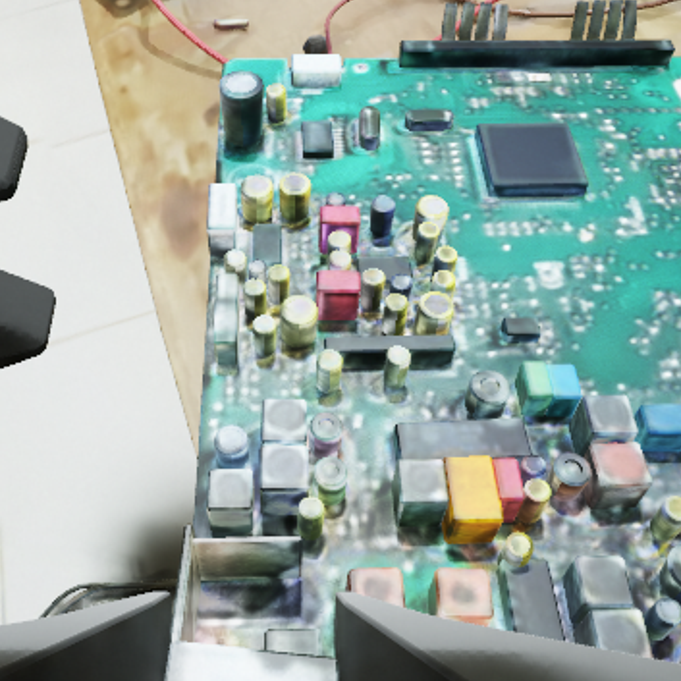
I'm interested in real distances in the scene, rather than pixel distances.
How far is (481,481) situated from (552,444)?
0.02 m

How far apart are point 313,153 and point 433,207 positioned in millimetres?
34

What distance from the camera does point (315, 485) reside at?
144 mm

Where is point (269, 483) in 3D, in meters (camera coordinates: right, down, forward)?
(-0.011, 0.022, 0.138)

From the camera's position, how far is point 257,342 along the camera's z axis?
16.0 cm

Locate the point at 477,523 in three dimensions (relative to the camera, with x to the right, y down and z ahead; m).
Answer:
(0.021, 0.028, 0.139)

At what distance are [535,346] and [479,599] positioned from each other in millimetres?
55

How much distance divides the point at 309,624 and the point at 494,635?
0.07 metres

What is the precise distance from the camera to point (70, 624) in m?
0.08

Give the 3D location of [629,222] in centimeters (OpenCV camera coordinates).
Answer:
(6.0, -2.5, 18.8)

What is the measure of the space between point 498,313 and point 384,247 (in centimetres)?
2.7

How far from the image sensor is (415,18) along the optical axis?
0.27 metres

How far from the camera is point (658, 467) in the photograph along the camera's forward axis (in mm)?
155

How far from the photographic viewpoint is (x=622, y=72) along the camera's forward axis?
0.22 metres

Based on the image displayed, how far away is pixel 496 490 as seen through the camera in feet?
0.46

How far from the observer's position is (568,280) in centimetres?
17.8

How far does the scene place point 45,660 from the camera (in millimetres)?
62

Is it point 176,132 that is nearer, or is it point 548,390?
point 548,390

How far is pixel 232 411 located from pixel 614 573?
0.07m
